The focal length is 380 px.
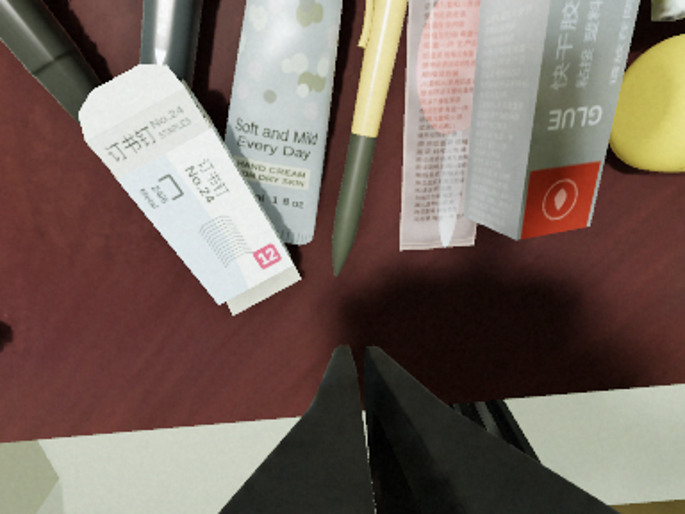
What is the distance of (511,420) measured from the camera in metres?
0.581

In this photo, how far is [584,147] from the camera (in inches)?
4.60

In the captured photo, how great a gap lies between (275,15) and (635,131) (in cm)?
11.6

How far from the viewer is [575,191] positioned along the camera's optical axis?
0.122 m

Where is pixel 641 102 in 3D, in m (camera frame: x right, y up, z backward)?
(0.092, 0.048, -0.125)

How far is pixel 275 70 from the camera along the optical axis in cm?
11.0

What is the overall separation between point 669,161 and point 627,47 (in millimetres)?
38

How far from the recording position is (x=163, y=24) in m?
0.107

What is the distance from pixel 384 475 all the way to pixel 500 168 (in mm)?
94

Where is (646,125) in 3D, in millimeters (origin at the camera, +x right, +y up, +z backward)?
(92, 40, -123)

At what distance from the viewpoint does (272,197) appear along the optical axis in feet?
0.458

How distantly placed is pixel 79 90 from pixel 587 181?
0.518ft

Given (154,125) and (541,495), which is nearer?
(541,495)

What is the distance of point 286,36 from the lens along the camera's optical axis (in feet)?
0.345

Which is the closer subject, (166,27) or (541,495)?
(541,495)

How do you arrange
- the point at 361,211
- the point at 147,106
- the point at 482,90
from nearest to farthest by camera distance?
the point at 147,106
the point at 482,90
the point at 361,211

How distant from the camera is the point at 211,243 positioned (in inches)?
5.09
